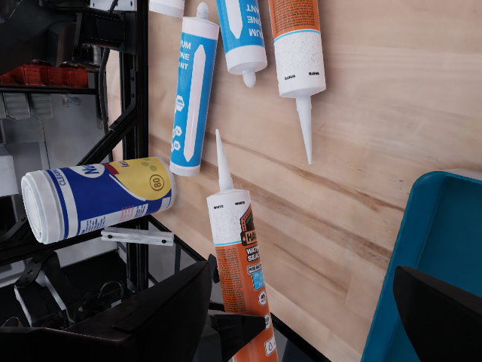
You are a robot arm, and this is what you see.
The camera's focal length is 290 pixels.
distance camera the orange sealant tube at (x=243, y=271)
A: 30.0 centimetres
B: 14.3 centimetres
A
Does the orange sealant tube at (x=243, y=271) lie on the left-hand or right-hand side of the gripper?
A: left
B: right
A
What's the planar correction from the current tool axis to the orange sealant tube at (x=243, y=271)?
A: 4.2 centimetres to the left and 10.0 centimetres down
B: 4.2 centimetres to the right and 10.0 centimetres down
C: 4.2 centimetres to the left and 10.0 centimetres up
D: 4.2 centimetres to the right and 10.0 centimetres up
A
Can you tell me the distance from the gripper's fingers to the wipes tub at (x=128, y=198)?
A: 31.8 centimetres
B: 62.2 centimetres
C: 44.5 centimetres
C
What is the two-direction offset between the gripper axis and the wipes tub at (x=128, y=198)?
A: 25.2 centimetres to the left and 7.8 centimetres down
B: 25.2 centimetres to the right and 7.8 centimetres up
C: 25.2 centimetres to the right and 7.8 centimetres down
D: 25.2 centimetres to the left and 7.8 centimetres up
A
